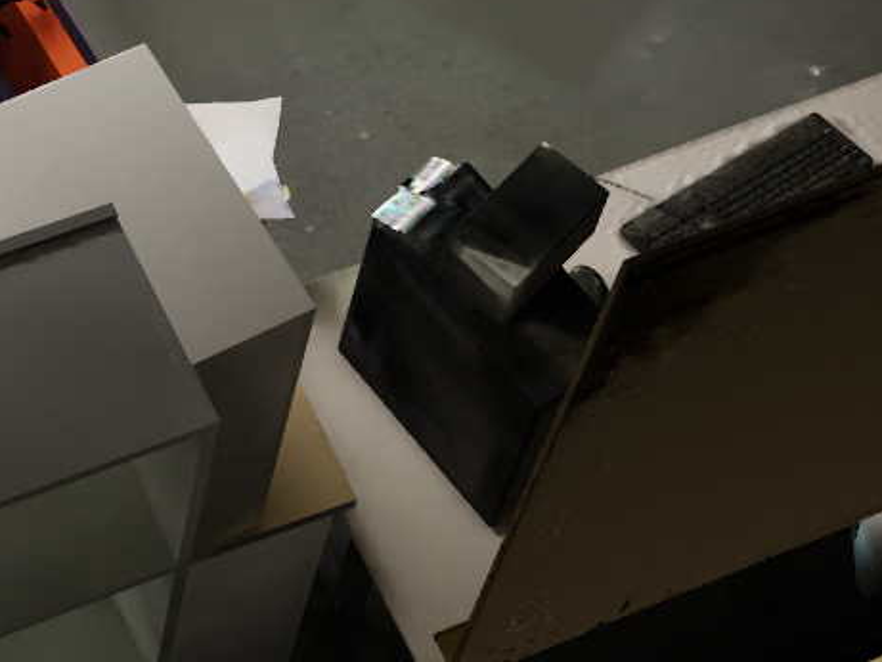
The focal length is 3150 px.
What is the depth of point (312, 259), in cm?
603.0
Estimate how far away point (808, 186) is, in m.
5.384
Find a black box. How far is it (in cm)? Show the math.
Pixel: (483, 253)
Endpoints: (463, 294), (583, 170)
Size in the image = √((583 - 463)² + (294 - 170)²) = 173 px
Physical size ≈ 25.9 cm
Distance from the camera = focal length · physical size / size in the image = 3150 · 25.9 / 173 = 471.6 cm
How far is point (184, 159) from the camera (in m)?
4.263
